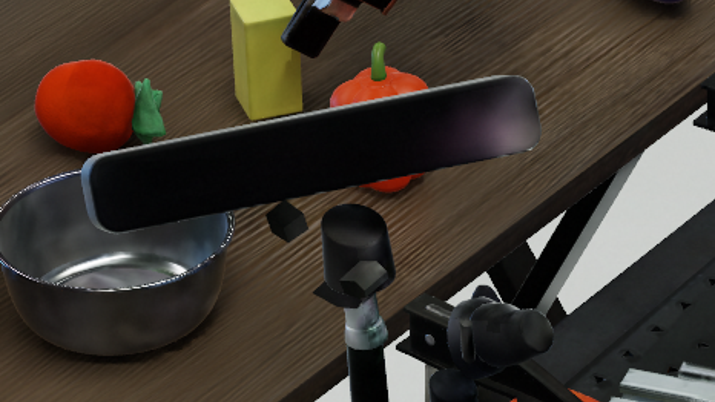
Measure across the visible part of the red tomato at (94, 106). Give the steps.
Actual span: about 6.5 cm
Opposite edges: (35, 106), (161, 106)
Span in pixels = 161 - 35 = 126 px
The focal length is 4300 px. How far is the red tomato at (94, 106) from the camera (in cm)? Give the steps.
Depth = focal length * actual span / span in pixels = 4300 * 6.5 / 126 = 221.8 cm
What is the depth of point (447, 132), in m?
1.645
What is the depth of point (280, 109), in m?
2.260
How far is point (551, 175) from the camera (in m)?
2.209
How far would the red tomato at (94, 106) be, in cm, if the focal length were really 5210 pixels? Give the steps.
Depth = focal length * actual span / span in pixels = 5210 * 6.5 / 126 = 268.8 cm
